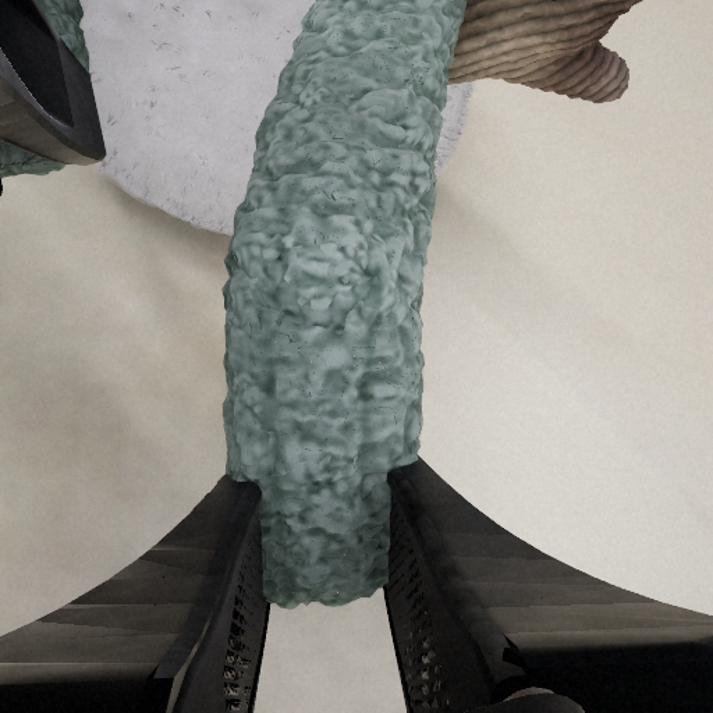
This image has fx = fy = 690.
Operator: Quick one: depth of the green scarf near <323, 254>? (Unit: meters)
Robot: 0.101
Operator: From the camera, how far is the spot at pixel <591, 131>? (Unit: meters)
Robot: 0.279
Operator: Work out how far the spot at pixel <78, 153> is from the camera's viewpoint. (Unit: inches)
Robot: 5.5
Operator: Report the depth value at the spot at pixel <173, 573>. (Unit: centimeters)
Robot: 7.8
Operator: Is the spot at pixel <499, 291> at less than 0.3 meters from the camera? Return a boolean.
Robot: true
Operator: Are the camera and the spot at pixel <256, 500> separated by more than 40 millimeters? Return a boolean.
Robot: true
